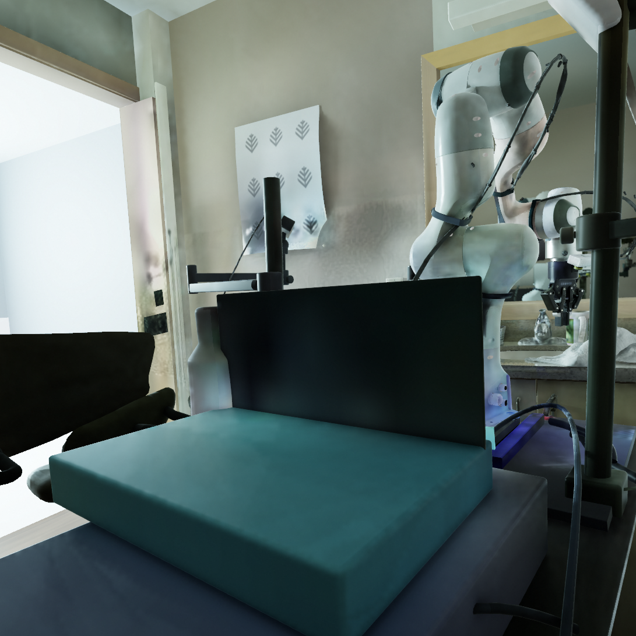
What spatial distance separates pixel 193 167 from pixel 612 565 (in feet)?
7.664

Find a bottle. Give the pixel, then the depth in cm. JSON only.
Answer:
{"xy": [211, 360], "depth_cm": 69.1}

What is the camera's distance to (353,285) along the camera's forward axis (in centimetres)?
54.8

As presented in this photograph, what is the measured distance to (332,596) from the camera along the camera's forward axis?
10.62 inches

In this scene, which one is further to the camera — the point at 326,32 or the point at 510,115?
the point at 326,32

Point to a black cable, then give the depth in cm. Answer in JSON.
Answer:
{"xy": [489, 610], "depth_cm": 33.9}

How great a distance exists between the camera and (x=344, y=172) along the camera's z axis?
1.951 metres

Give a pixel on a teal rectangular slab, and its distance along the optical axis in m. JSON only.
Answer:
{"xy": [248, 513], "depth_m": 0.346}

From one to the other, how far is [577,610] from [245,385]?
47.3 cm

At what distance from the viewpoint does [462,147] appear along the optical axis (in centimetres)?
85.6

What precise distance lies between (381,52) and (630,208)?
109.1cm

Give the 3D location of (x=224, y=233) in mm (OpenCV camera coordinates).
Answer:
(-457, -412, 2288)

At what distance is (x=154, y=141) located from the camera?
2281 mm

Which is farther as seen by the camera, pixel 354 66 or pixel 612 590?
pixel 354 66

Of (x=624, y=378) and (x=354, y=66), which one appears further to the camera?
(x=354, y=66)

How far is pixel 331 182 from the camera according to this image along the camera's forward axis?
6.510ft

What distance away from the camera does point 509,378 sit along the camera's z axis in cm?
91.6

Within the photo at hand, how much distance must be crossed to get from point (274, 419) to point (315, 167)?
1.586 m

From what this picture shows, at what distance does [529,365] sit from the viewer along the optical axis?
1123 mm

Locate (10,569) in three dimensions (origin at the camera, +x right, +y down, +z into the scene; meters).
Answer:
(-0.261, 0.215, 0.390)
